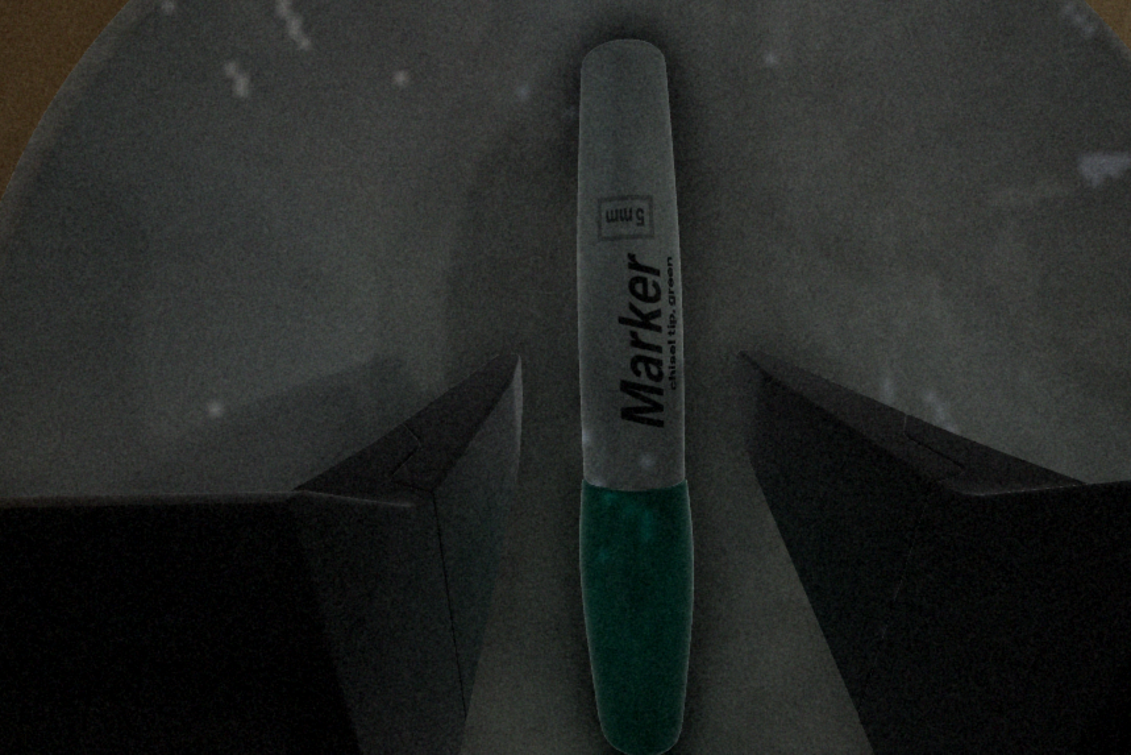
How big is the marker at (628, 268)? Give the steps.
Physical size ≈ 8.3 cm
Edge pixels: (624, 39), (633, 489)
Apparent size = √((633 - 624)² + (489 - 39)²) = 450 px
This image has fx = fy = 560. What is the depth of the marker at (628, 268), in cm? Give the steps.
Depth = focal length · physical size / apparent size = 560 · 8.3 / 450 = 10.3 cm
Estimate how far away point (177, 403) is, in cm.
9.4
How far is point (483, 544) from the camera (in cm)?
7.7
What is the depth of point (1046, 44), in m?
0.083
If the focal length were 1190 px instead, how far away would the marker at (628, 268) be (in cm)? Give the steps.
Depth = focal length · physical size / apparent size = 1190 · 8.3 / 450 = 21.9 cm
